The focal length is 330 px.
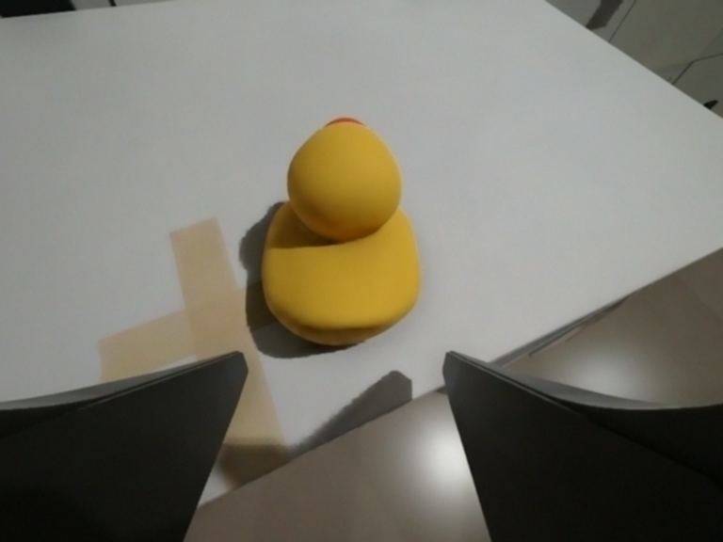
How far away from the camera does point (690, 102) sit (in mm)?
271

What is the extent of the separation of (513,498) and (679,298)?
142.9 cm

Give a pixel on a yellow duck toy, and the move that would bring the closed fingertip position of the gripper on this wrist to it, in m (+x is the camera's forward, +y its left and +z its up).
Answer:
(346, 197), offset (-0.011, -0.001, 0.059)

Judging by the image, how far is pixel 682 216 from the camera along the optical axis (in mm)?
203

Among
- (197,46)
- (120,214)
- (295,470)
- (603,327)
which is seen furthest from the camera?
(603,327)

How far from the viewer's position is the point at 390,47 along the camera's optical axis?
28.4 cm

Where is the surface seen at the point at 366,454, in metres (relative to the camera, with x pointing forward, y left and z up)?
(0.791, -0.013, -0.443)

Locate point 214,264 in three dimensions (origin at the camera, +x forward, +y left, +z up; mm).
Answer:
(164, 74, 3)

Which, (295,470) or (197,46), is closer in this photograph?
(197,46)

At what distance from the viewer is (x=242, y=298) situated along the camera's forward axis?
0.156m

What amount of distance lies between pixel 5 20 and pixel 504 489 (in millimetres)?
452

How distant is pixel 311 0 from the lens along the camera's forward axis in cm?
32.0

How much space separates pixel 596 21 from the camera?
0.552 m

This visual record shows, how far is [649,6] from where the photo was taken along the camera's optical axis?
0.575 metres

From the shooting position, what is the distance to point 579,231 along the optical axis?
192 millimetres

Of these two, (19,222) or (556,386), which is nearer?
(556,386)

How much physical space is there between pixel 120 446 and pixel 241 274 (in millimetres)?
107

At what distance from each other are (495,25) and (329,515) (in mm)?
905
